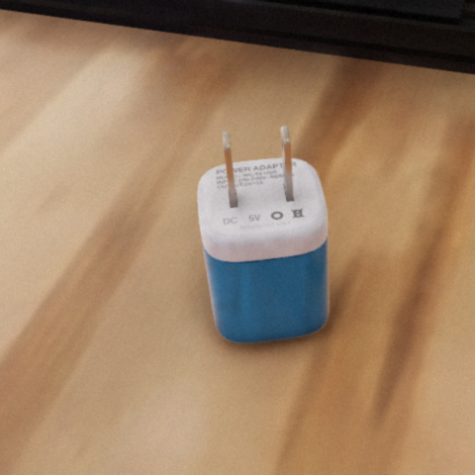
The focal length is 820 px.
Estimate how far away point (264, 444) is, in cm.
17.9
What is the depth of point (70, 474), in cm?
17.4
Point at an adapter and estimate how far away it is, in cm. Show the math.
Position in the image: (271, 294)
Edge pixels: (257, 160), (275, 340)
Size in the image = √((275 − 257)² + (340 − 160)²) = 181 px
Real size ≈ 4.3 cm
Depth = focal length × real size ÷ size in the image = 820 × 4.3 ÷ 181 = 19.5 cm
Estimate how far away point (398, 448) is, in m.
0.178
